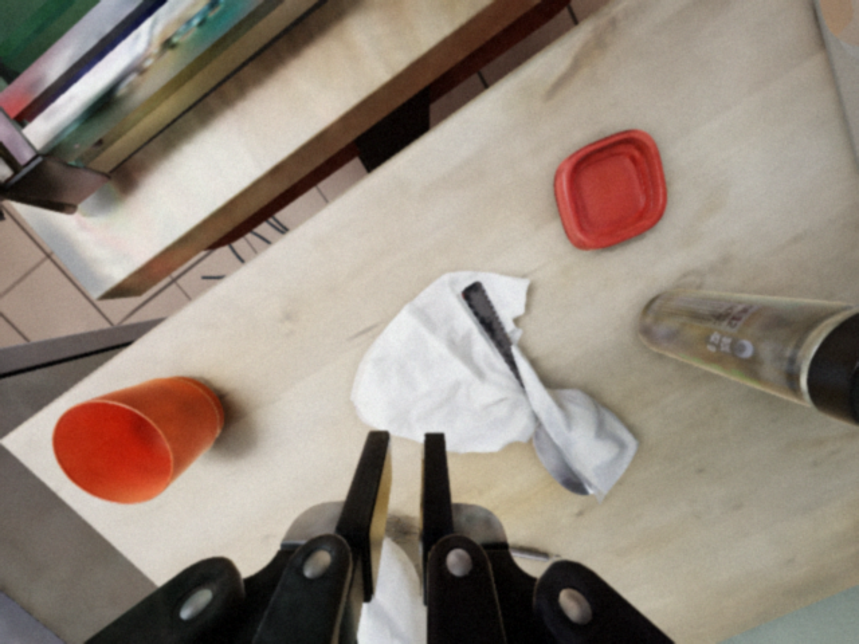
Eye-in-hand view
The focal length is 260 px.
[request] i need the depth for the orange cup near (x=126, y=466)
Report lengths in meters. Tell me briefly.
[reply] About 0.190 m from the camera.
[request] Where is the spice bottle near (x=757, y=333) left-right relative to the gripper fingers, and how far in meters? Tell me briefly.
[reply] For the spice bottle near (x=757, y=333): 0.162 m right.
[request] How far off is the red lid near (x=603, y=181) from the hand's fingertips in meters? Tell me briefly.
[reply] approx 0.203 m
[request] Estimate the straight-line distance from the gripper tips to the white napkin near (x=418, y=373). Report lengths in meters. Tell me briefly.
[reply] I estimate 0.102 m.
[request] How far do I need to slide sideways to line up with the dark utensil near (x=499, y=338) in meters? Tell me briefly.
[reply] It's 0.059 m right.
